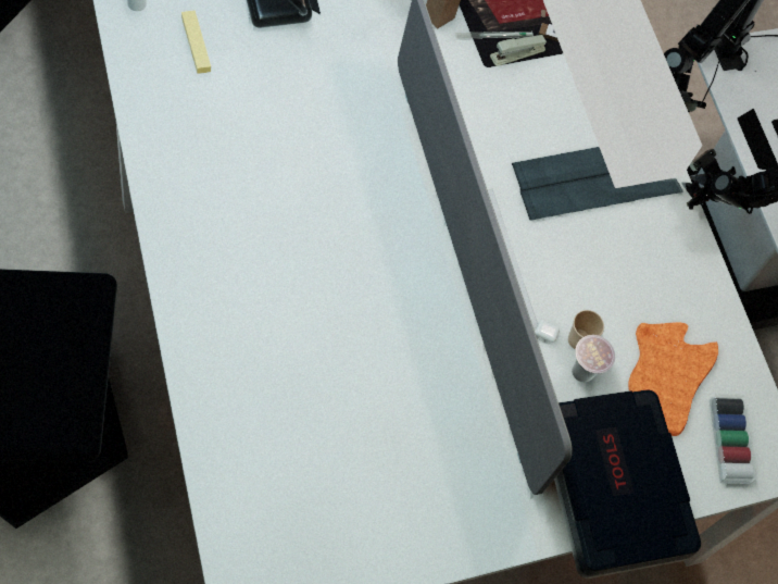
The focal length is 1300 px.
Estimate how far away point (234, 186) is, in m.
3.125
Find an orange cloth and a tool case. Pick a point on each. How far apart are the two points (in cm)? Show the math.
Orange cloth: at (682, 376), depth: about 307.6 cm
Tool case: at (627, 482), depth: about 283.4 cm
Difference in the image plane: about 25.2 cm
Depth difference = 307.6 - 283.4 = 24.2 cm
Distance = sqrt(difference in the image plane^2 + depth difference^2) = sqrt(25.2^2 + 24.2^2) = 34.9 cm
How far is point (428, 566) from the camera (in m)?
2.757
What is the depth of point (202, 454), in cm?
278.8
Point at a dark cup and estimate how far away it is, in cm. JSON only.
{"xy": [602, 357], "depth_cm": 295.0}
